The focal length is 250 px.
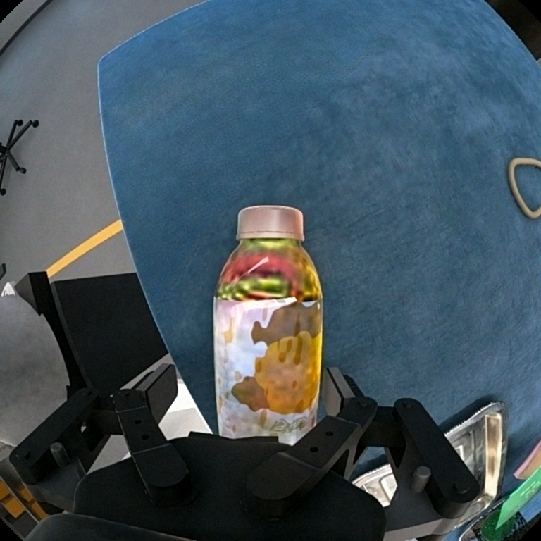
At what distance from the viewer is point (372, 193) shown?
164 millimetres

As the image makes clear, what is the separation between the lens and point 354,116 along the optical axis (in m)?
0.161

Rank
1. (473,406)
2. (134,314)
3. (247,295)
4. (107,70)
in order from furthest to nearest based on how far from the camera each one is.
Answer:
(134,314), (107,70), (473,406), (247,295)

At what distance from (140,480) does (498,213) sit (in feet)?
0.905

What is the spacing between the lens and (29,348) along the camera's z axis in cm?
15.0

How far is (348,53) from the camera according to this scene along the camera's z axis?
0.515 ft

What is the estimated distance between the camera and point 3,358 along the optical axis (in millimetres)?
120

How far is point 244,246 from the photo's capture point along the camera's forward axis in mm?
131

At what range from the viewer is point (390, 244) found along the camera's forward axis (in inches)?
6.47

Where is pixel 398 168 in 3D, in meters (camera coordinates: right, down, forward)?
(0.095, -0.075, 0.160)

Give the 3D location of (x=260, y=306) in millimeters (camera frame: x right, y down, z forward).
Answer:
(-4, 16, 116)

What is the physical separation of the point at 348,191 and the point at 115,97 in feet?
0.809

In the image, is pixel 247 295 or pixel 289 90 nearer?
pixel 247 295

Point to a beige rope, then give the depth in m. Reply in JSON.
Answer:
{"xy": [536, 213], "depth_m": 0.138}

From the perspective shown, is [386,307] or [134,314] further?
[134,314]

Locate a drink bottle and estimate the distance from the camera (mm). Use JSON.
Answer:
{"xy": [266, 315], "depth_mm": 115}

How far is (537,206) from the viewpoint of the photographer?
0.470 feet

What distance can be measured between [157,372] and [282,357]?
67 mm

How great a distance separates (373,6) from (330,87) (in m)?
0.153
